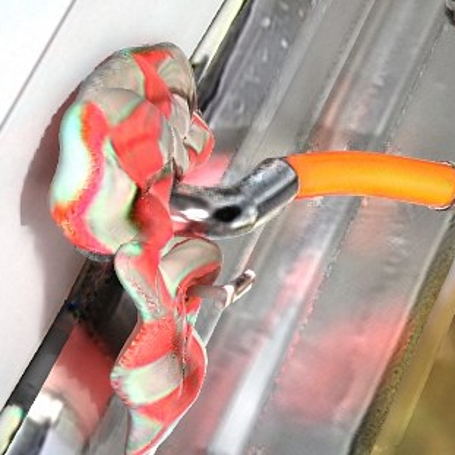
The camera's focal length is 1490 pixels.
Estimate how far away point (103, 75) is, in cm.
56.8
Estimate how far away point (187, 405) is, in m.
0.64
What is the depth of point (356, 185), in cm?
65.4
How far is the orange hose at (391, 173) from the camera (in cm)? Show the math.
True size ≈ 2.0 cm
Edges: (390, 198), (393, 155)
Size in the image = √((393 - 390)² + (198 - 155)²) = 43 px
Distance from the camera = focal length × true size / size in the image = 1490 × 2.0 / 43 = 69.3 cm
